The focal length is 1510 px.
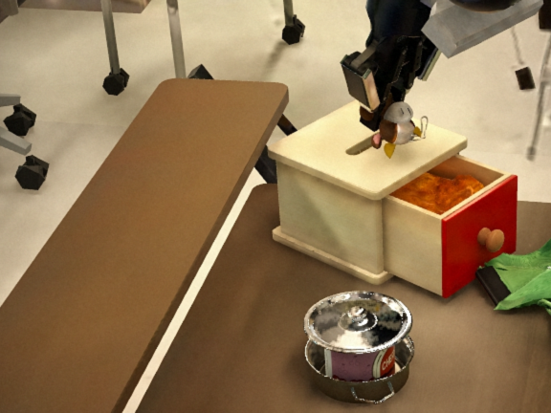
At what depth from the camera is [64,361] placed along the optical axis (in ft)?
4.01

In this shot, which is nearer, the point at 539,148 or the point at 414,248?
the point at 414,248

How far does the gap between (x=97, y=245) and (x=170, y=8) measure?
5.804 ft

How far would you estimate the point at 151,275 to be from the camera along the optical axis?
1.32 metres

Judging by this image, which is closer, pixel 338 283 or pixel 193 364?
pixel 193 364

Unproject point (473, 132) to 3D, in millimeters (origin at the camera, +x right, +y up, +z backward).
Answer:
(441, 165, -3355)

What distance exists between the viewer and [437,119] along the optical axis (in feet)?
11.23

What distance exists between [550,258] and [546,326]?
102mm

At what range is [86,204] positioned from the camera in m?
1.45

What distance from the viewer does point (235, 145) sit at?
152.9 cm

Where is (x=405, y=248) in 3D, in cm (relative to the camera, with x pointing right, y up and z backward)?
(12.8, -4.1, -149.1)

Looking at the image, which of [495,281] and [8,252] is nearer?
[495,281]

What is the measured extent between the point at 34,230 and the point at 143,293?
1.81m

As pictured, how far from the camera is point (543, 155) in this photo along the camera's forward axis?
3.24 m

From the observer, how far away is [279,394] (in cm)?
137.6

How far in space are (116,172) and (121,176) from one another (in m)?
0.01

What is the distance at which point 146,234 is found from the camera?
1.39m
